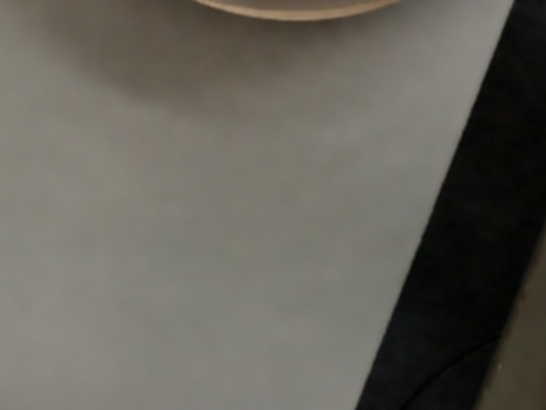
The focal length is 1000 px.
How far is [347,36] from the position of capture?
0.29m

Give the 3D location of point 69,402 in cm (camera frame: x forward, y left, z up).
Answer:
(28.1, 5.7, -5.5)

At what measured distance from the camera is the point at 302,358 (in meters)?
0.28

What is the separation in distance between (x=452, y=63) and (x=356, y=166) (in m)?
0.04

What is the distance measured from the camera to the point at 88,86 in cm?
29.2

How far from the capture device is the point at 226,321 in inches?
11.10

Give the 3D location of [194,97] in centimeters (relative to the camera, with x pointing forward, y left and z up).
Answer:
(29.0, 2.3, 3.1)

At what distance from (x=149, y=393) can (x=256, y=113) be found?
0.279 feet

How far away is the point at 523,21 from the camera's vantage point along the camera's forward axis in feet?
3.44

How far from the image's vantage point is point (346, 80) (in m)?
0.29

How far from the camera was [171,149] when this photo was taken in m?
0.29

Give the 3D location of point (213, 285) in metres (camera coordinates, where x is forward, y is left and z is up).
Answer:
(0.283, 0.017, -0.023)

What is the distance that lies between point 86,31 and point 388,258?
4.33 inches

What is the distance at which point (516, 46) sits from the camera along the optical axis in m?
1.05

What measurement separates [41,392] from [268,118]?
100mm

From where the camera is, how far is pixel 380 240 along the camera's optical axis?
28.2cm
